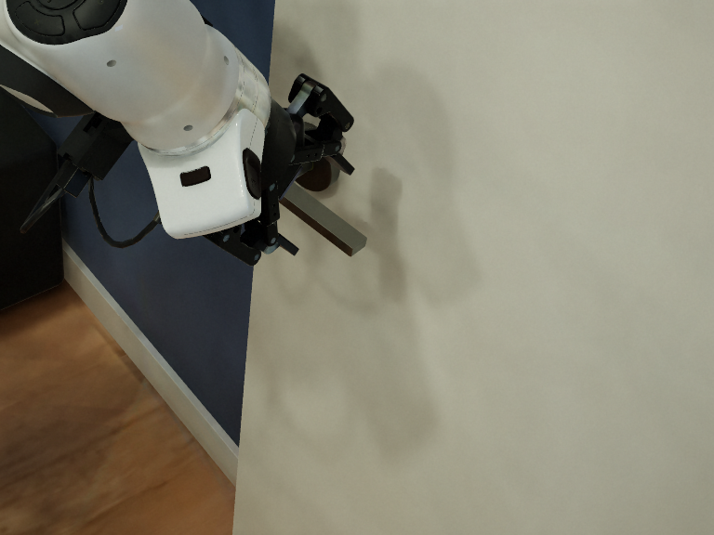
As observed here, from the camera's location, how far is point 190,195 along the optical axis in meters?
0.750

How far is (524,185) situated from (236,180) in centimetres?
27.9

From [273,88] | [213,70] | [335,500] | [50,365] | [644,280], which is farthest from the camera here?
[50,365]

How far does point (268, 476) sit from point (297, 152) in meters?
0.694

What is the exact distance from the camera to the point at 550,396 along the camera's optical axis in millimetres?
1032

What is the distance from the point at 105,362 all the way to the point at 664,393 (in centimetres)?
132.6

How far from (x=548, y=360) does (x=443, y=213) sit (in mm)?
155

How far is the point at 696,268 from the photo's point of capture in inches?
33.68

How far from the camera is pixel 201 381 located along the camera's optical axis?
6.228ft

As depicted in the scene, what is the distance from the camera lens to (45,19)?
0.638 meters

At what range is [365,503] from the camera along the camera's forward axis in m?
1.337

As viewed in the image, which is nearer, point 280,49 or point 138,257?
point 280,49

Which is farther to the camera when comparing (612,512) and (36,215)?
(612,512)

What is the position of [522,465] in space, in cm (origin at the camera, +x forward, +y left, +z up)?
(111.0, -15.5, -18.7)

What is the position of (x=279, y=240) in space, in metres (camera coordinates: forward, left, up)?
(0.912, 0.060, 0.021)

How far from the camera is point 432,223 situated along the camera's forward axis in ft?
3.348

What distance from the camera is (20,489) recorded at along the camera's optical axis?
6.149 ft

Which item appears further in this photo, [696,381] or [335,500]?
[335,500]

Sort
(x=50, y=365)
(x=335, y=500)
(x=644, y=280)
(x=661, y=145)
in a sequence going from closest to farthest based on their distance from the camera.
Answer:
(x=661, y=145), (x=644, y=280), (x=335, y=500), (x=50, y=365)

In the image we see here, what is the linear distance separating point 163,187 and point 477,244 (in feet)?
1.087

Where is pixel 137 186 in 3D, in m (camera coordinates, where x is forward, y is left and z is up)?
(1.793, 0.334, 0.124)

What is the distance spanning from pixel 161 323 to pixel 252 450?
1.765ft

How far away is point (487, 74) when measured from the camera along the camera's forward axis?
89.4 cm
